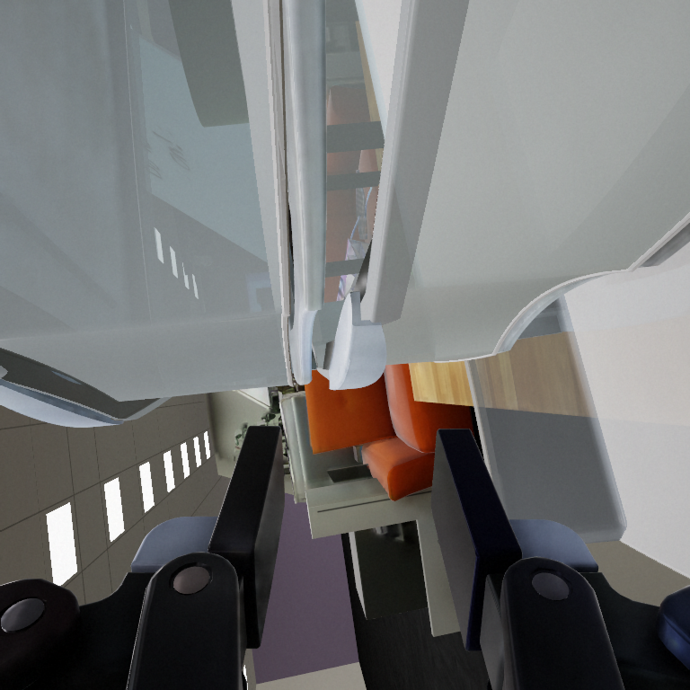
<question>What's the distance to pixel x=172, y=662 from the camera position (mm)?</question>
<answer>57 millimetres</answer>
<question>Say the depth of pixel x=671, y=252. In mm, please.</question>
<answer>112 millimetres</answer>
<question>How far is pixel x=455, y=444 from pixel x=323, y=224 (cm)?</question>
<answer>5.3 centimetres</answer>
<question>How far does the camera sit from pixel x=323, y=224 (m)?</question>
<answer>0.079 metres</answer>
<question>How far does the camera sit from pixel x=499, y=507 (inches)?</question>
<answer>3.4 inches</answer>
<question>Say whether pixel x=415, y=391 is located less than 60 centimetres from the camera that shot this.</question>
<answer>nope</answer>
